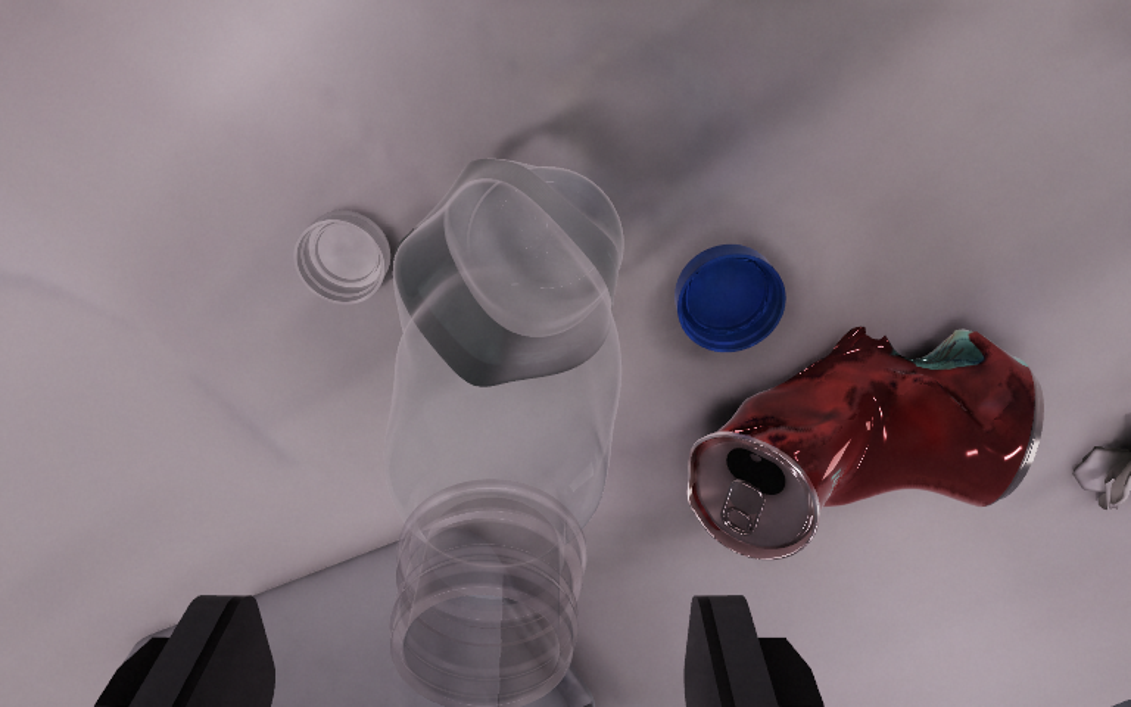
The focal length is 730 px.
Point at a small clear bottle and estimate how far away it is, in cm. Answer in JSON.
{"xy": [492, 460], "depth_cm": 12.5}
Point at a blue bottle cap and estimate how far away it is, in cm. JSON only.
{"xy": [744, 285], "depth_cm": 27.8}
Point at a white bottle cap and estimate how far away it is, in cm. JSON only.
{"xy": [330, 259], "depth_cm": 27.3}
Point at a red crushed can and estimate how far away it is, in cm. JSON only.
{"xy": [793, 452], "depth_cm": 25.9}
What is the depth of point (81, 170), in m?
0.26
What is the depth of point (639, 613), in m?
0.36
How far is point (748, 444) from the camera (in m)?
0.27
